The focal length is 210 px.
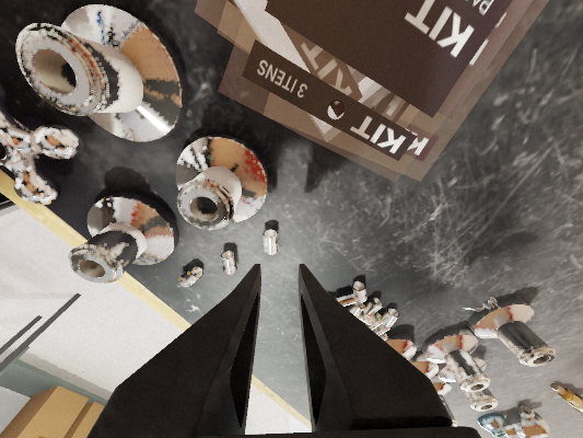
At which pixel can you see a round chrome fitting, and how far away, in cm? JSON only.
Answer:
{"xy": [116, 225], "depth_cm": 12.9}

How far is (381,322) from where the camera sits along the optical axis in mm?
199

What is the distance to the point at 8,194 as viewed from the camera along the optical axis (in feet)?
0.448

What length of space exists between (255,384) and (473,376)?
0.246 m

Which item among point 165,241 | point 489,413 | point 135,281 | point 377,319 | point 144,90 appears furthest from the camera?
point 489,413

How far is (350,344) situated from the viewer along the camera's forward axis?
0.054 metres

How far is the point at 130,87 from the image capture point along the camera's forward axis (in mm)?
90

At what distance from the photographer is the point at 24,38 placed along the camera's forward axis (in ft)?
0.217

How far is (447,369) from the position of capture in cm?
25.1

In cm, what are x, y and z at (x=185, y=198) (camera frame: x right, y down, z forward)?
(-4.9, -0.9, 9.5)

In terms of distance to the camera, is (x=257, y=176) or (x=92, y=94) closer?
(x=92, y=94)

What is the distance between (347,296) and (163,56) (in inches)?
7.95

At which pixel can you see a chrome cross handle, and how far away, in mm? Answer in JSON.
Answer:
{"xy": [41, 142], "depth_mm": 97}

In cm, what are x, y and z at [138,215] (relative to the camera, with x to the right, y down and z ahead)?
(-10.0, -0.2, 13.3)

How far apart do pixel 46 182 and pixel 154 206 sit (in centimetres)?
5.2

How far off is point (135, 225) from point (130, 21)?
105mm

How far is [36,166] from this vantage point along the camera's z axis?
0.111m

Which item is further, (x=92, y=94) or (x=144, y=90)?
(x=144, y=90)

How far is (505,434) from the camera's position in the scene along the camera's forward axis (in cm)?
33.6
